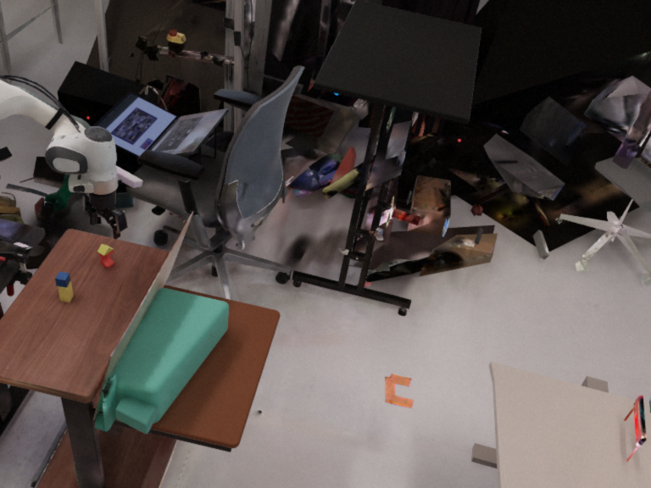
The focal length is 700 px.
Input: Can you tell if the silver laptop at [139, 130] is closer to the camera than the tan sheet at [119, 351]?
Output: No
Input: I'm checking: the grey chair at [233, 213] further than 4 feet from the camera?
Output: Yes
Input: Quick one: depth of the teal container at [149, 374]?
Output: 6.1 feet
